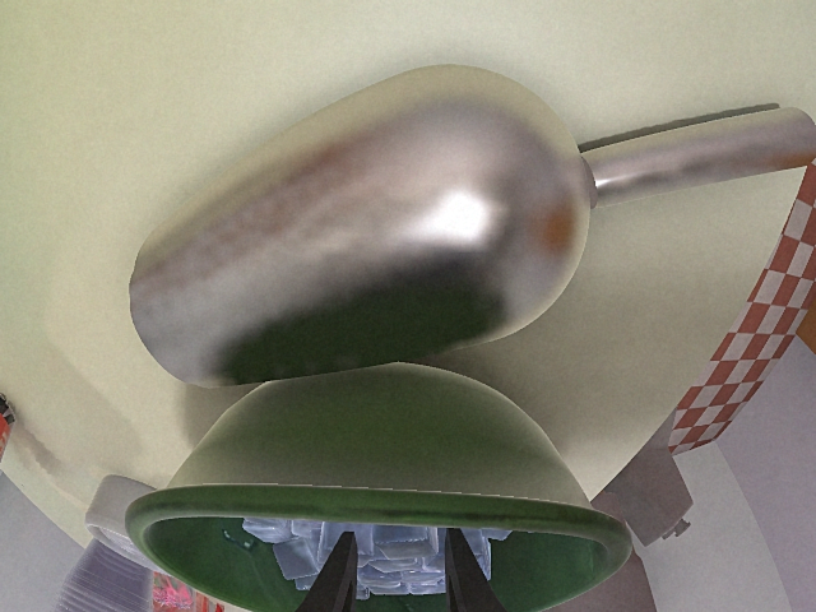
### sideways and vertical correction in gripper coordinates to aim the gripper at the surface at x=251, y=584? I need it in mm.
Aligning the claw with the surface at x=251, y=584 in the gripper's own frame takes 73 millimeters left and 74 millimeters down.

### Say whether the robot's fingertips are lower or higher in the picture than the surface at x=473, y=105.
In the picture, the robot's fingertips appear lower than the surface at x=473, y=105.

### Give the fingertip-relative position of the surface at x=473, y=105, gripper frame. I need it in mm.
The fingertips need to go 14 millimeters right, 114 millimeters up and 7 millimeters forward.

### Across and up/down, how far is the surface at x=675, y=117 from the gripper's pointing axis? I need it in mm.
The alignment correction needed for the surface at x=675, y=117 in the gripper's frame is 76 millimeters right and 121 millimeters up.

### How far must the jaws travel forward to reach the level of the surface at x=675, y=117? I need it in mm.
30 millimeters more.

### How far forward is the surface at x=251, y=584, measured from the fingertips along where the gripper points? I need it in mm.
8 millimeters or so.

